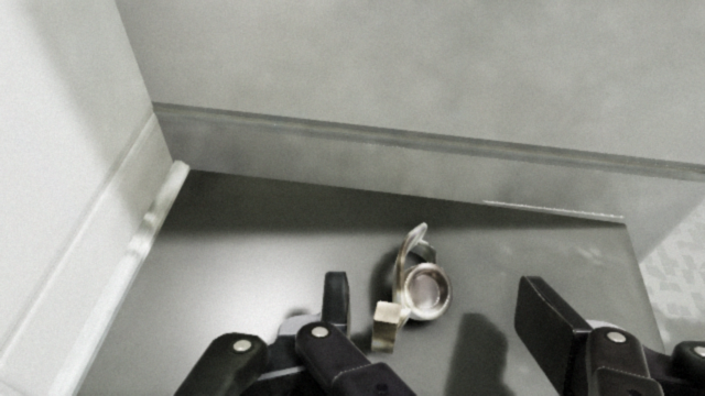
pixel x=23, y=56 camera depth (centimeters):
11.8
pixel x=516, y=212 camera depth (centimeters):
21.1
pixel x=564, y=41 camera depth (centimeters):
14.7
